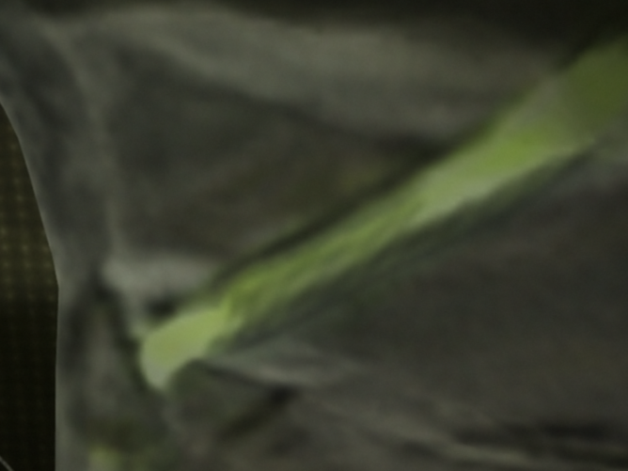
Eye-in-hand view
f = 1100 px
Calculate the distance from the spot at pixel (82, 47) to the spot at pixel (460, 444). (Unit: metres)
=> 0.082 metres
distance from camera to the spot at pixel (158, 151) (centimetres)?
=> 16.2 centimetres
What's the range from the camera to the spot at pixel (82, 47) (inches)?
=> 6.3 inches
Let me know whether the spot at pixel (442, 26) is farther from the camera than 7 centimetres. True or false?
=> True
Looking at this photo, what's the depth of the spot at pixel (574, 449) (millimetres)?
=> 159 millimetres
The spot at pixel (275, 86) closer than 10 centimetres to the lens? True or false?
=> False
